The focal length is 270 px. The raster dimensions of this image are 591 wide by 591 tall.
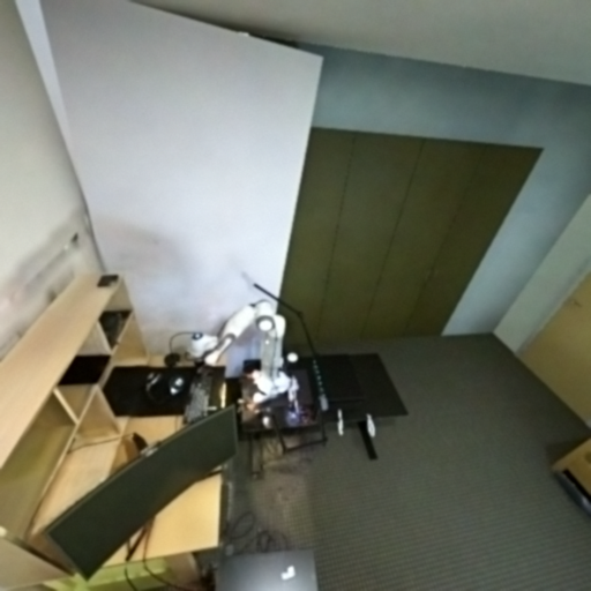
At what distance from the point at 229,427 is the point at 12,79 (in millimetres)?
1904

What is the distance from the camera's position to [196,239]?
6.611 feet

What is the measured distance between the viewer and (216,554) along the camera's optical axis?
183.8 centimetres

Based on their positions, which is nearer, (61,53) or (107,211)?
(61,53)

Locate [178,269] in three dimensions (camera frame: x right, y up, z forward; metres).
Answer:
(-0.907, 0.201, 2.126)

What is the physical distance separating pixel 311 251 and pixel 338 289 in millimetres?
596

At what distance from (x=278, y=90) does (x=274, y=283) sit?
4.387ft

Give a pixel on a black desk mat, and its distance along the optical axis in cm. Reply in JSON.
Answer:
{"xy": [118, 379], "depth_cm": 192.6}

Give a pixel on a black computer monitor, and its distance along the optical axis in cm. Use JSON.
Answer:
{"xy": [90, 535], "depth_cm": 101.7}

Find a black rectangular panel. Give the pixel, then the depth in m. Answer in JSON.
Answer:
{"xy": [338, 366], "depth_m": 2.103}

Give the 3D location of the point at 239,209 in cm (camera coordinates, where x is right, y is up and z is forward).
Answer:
(-39.7, 61.0, 194.7)

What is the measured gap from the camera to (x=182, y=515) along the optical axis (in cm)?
137.5

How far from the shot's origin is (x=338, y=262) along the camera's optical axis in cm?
282.6

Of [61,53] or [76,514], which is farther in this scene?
[61,53]

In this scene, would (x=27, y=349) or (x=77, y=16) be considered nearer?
(x=27, y=349)

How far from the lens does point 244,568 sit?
4.808 ft

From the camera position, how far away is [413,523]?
207.5 cm

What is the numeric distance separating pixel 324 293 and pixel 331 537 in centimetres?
206.1

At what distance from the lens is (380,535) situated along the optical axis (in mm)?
2001

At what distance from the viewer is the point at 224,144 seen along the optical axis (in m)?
1.699
